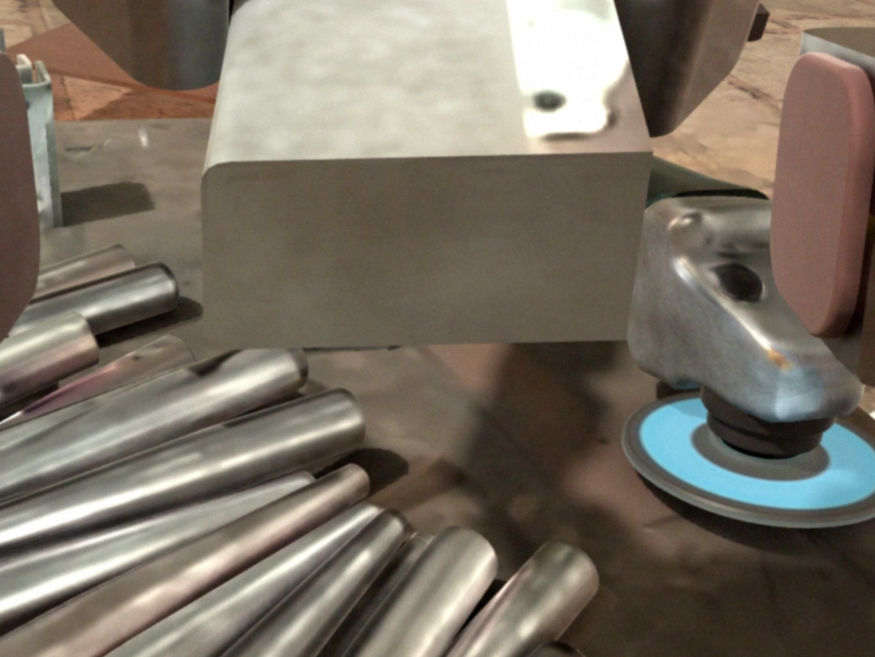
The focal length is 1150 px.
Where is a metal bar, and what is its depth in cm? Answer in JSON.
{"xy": [461, 584], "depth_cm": 32.8}
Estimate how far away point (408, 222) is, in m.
0.19
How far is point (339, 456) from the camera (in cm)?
42.1
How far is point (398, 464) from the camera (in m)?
0.42
